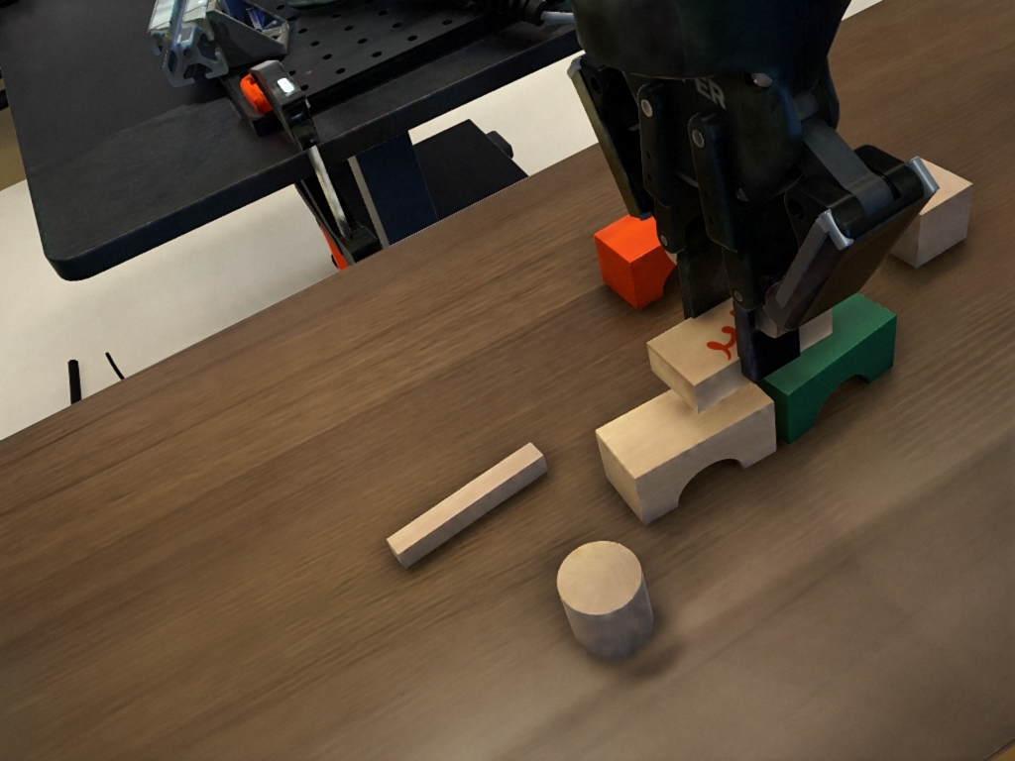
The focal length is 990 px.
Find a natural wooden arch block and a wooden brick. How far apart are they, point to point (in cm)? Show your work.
Natural wooden arch block: at (652, 468), depth ≈ 35.7 cm
Wooden brick: at (695, 352), depth ≈ 34.8 cm
Offset across the image ≈ 4.4 cm
Depth offset = 35.7 - 34.8 = 0.9 cm
Distance = sqrt(offset across the image^2 + depth offset^2) = sqrt(4.4^2 + 0.9^2) = 4.5 cm
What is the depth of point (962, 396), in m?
0.386
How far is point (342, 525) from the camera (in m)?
0.409
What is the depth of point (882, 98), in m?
0.532
